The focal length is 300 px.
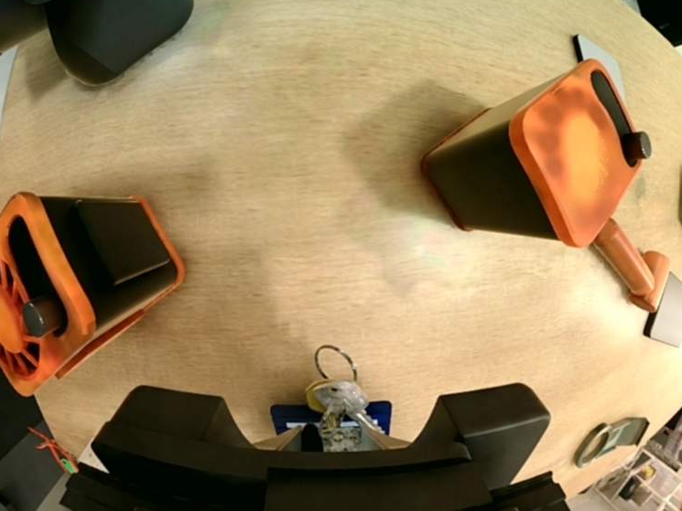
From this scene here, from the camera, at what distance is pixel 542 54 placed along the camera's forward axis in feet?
0.541

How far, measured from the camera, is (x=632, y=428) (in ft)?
0.774

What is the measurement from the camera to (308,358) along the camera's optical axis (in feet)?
0.571

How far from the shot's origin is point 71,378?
157mm

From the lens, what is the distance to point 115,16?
87 mm

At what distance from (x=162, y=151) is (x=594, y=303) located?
34.5 cm

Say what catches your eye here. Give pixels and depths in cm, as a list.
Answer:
- fan [573, 152]: 7.8 cm

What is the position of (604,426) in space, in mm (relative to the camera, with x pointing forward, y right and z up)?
(225, 315, -206)

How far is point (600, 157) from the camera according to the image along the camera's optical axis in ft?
0.263

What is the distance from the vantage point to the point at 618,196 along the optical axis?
0.274ft

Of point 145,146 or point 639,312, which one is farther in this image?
point 639,312

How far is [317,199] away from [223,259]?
0.061m

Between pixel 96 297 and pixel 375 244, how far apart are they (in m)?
0.138

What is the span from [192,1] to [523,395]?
0.748 ft

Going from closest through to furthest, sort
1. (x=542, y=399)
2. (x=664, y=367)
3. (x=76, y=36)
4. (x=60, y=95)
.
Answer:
(x=76, y=36)
(x=60, y=95)
(x=542, y=399)
(x=664, y=367)

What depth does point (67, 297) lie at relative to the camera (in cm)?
6.6

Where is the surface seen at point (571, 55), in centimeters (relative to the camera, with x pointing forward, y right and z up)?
(16.8, 19.9, 17.2)
